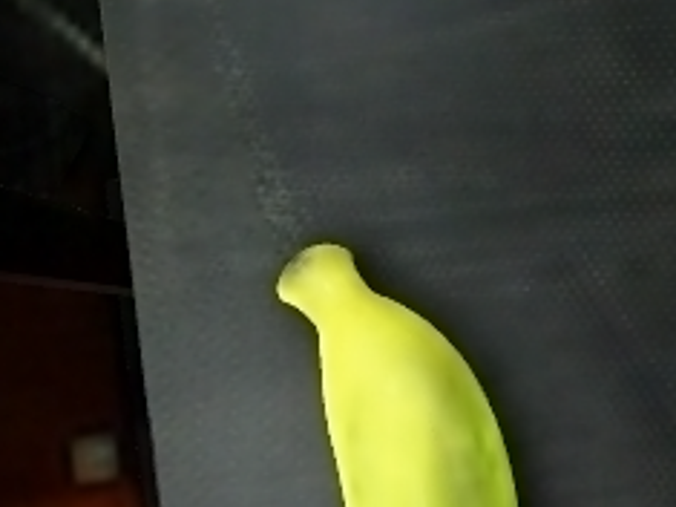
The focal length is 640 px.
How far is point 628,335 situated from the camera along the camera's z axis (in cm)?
11.8

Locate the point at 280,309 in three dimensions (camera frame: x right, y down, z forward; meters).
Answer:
(-0.009, 0.012, 0.139)

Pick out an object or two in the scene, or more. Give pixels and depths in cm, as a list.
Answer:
- yellow banana [404, 445]: 9.8 cm

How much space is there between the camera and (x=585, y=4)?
12.9cm

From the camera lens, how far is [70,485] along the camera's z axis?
38.65 inches

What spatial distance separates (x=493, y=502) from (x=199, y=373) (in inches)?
2.70

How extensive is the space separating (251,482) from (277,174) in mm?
63

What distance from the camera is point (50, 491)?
3.243 feet

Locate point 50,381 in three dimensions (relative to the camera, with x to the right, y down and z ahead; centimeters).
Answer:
(-36.2, 18.0, 100.9)

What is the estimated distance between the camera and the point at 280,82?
0.145 meters

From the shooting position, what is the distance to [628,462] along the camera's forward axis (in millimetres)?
114

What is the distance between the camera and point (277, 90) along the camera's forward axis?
14.5 centimetres

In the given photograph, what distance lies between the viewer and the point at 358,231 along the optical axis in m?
0.136
